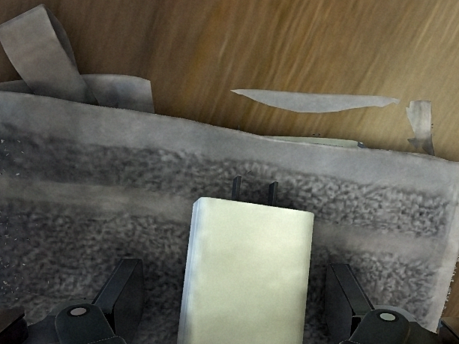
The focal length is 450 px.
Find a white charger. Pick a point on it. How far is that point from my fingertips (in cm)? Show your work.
Where the fingertips would meet: at (235, 277), depth: about 17.2 cm
White charger: at (263, 309), depth: about 13.6 cm
Ahead = object depth - fingertip depth = 13.6 - 17.2 = -3.6 cm
Right of the fingertips: about 0.9 cm
Down from the fingertips: about 0.6 cm
Distance = sqrt(ahead^2 + right^2 + down^2) = sqrt((-3.6)^2 + 0.9^2 + 0.6^2) = 3.8 cm
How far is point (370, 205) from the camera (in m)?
0.157
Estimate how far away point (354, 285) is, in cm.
14.3
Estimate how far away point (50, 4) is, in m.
0.152
